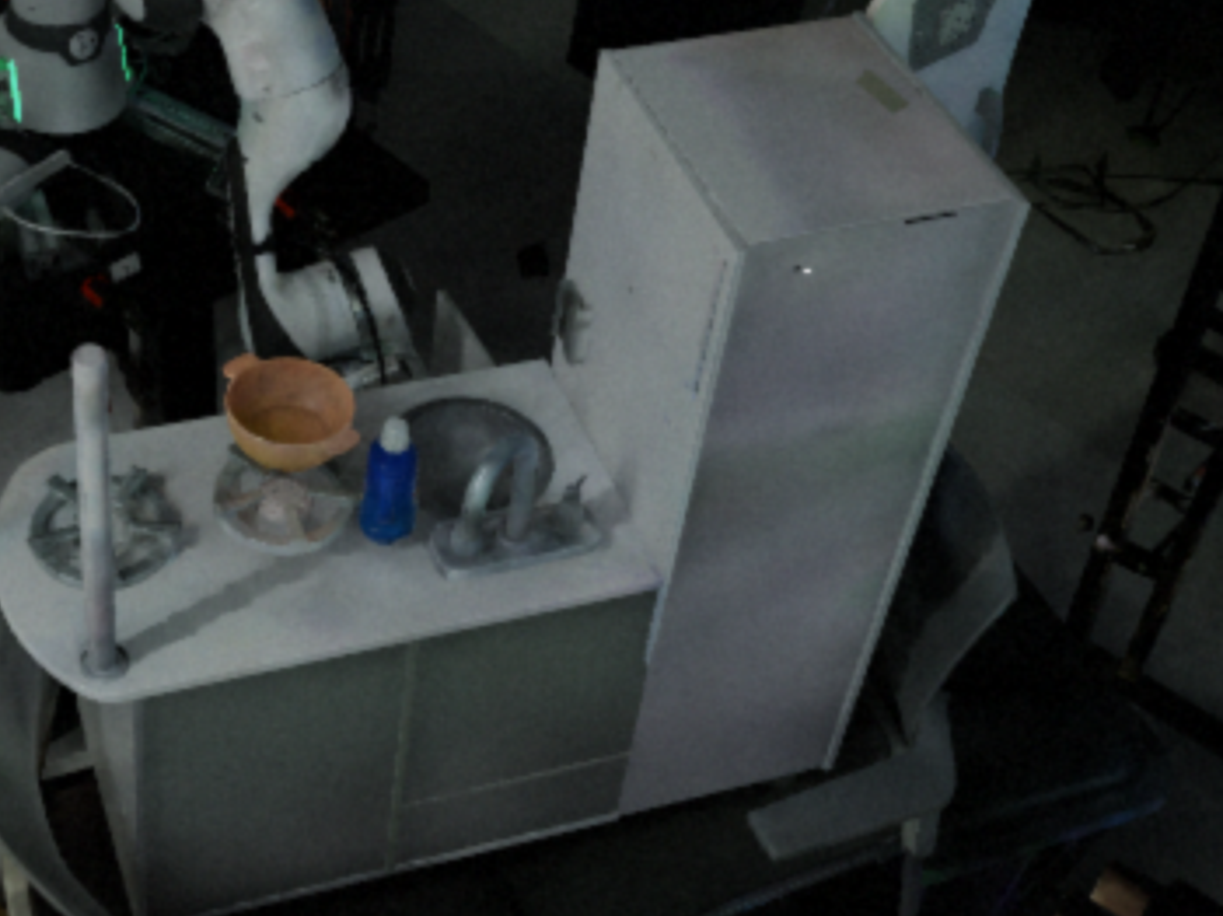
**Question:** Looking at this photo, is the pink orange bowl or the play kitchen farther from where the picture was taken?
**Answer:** the pink orange bowl

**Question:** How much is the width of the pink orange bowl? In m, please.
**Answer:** 0.12 meters

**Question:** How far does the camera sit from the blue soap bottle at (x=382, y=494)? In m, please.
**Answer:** 1.80 meters

